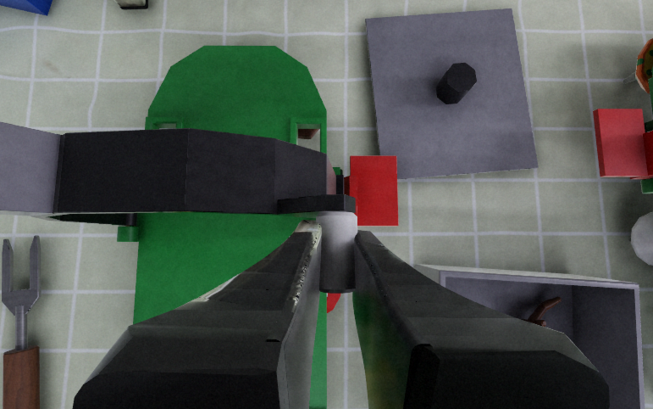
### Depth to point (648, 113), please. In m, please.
Depth: 0.25 meters.

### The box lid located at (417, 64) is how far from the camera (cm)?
Depth: 24 centimeters.

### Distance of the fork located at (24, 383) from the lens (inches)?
Close to 8 inches.

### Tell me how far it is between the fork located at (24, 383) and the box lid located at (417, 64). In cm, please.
They're about 34 centimeters apart.

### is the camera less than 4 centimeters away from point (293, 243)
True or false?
False

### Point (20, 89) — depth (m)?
It's roughly 0.25 meters from the lens.

